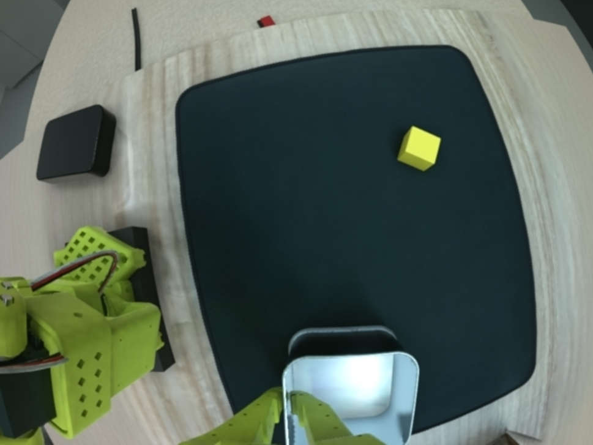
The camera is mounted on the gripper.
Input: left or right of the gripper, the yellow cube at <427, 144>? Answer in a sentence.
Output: Relative to the gripper, the yellow cube at <427, 144> is on the right.
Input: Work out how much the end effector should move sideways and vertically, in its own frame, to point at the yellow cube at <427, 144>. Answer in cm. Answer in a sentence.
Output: In gripper coordinates, pointing the fingers straight at the yellow cube at <427, 144> calls for a shift of 6.9 centimeters to the right and 13.5 centimeters up.
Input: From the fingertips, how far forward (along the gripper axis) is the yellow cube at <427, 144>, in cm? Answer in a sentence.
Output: The axial distance from the jaws to the yellow cube at <427, 144> is 1.7 centimeters.
